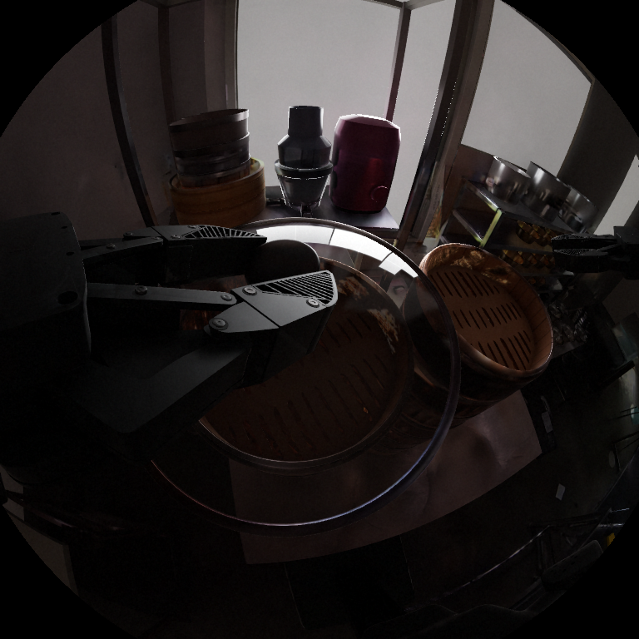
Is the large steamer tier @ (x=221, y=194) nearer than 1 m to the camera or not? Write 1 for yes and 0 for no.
1
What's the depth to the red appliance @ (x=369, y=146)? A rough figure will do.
0.50 m.
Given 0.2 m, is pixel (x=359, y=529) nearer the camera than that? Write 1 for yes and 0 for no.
0
